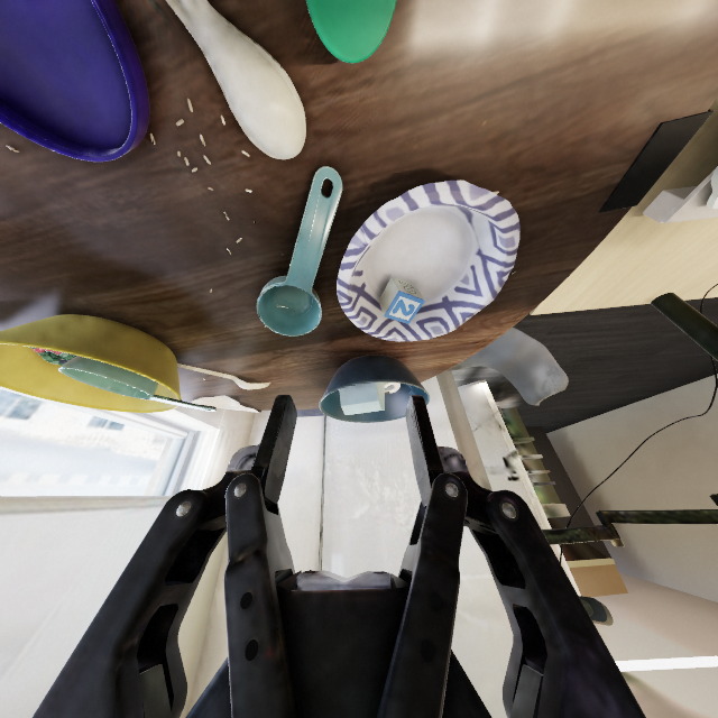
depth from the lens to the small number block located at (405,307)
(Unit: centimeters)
Maybe 20.3 cm.
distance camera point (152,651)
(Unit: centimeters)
Looks like 6.4 cm.
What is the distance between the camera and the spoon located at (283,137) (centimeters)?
About 12.1 cm.
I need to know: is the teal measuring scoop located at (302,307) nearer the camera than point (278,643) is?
no
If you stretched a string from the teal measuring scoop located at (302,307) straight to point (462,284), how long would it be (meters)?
0.173 m
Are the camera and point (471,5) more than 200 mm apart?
no
